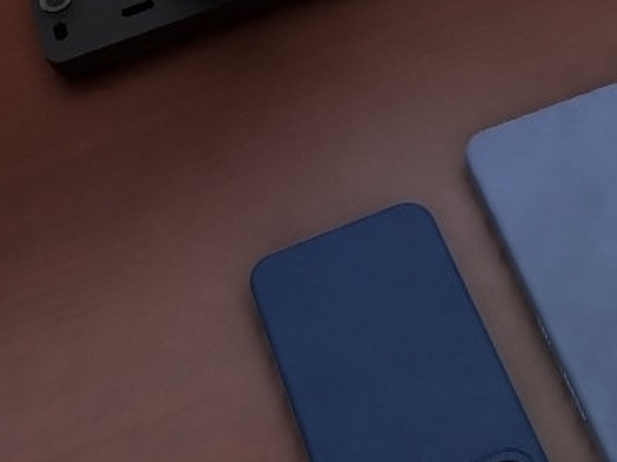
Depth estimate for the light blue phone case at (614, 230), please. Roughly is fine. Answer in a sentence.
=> I'd estimate 37 centimetres.
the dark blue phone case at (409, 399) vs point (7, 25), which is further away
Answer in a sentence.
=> My answer is point (7, 25).
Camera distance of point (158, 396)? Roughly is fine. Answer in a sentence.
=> Point (158, 396) sits about 38 centimetres away.
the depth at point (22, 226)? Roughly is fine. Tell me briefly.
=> 43 centimetres from the camera.
